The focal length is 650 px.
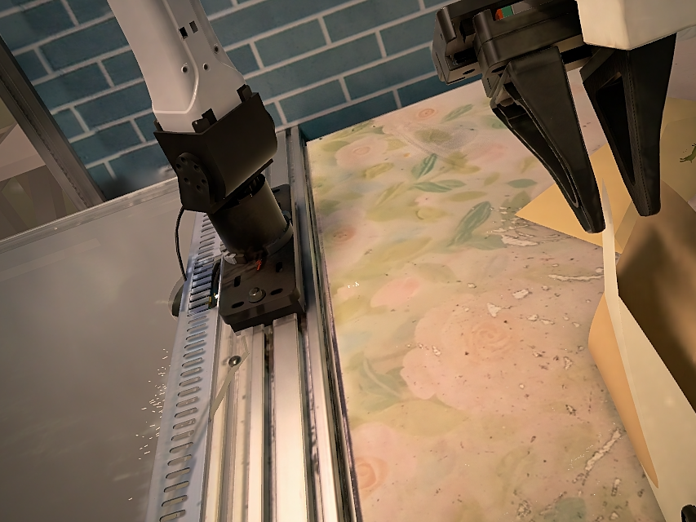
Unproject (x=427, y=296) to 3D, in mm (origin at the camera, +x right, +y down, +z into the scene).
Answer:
(63, 28, 514)

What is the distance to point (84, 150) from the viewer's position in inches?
34.45

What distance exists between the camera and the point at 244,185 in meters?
0.569

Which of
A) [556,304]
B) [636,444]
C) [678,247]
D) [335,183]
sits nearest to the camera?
[678,247]

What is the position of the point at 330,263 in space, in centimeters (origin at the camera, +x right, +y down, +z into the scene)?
(-1.6, 0.2, 59.5)

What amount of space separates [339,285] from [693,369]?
1.047ft

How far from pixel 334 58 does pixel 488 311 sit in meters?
0.482

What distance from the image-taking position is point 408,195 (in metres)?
0.645

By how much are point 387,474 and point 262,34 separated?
0.600 meters

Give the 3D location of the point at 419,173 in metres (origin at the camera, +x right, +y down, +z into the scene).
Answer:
(0.075, -0.091, 0.672)

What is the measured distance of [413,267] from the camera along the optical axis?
54.9 centimetres

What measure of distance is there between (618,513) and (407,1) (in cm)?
66.0

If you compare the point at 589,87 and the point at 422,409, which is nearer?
the point at 589,87

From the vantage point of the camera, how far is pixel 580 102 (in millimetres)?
679

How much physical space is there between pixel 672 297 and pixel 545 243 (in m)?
0.197

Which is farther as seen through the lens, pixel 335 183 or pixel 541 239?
pixel 335 183

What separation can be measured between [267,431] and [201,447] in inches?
1.86

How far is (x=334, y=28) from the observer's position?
0.814 meters

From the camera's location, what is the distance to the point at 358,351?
48.9 centimetres

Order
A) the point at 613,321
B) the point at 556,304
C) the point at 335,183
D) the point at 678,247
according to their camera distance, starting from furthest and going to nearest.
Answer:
the point at 335,183 → the point at 556,304 → the point at 613,321 → the point at 678,247

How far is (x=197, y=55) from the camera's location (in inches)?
18.88

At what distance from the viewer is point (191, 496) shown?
0.429 m

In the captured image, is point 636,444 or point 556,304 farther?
point 556,304
